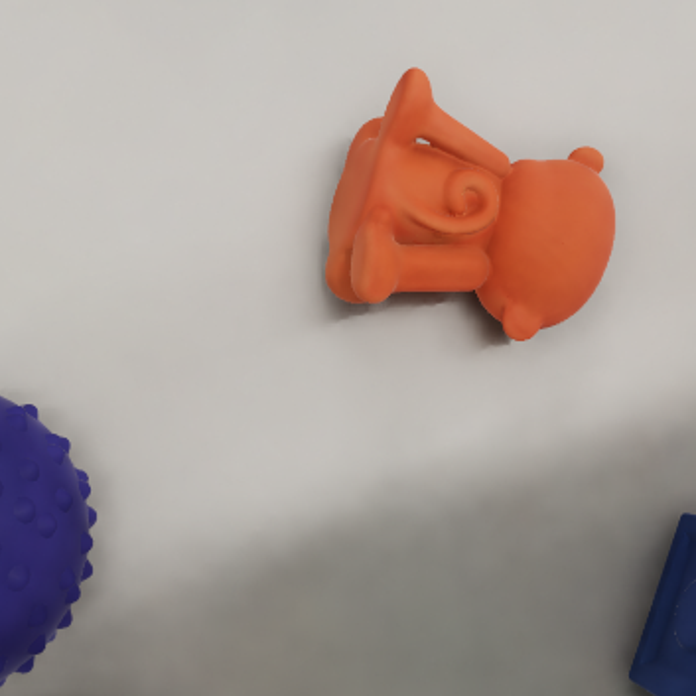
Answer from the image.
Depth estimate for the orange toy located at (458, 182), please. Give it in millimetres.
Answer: 242 millimetres
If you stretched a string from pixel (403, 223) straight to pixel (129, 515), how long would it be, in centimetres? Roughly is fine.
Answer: 12 centimetres
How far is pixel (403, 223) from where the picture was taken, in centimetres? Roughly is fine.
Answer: 24 centimetres
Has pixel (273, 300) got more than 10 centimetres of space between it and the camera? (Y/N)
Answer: Y
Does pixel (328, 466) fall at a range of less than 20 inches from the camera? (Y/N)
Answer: Y
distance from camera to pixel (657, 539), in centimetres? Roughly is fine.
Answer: 28 centimetres
